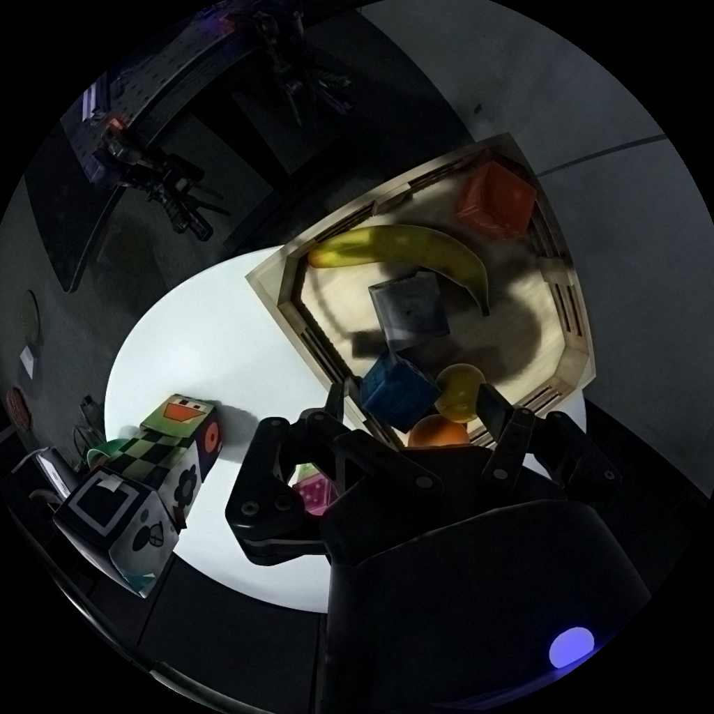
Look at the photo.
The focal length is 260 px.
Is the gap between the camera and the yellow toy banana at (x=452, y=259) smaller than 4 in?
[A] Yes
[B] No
B
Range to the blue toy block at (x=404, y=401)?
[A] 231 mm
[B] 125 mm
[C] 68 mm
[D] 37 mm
A
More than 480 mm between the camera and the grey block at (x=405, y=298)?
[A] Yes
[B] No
B
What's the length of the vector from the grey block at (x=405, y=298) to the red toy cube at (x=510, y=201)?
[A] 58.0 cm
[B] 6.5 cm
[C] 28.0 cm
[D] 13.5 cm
D
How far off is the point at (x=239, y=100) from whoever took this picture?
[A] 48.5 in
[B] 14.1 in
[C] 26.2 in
C
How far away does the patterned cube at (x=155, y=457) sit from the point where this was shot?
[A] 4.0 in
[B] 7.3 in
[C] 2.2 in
B
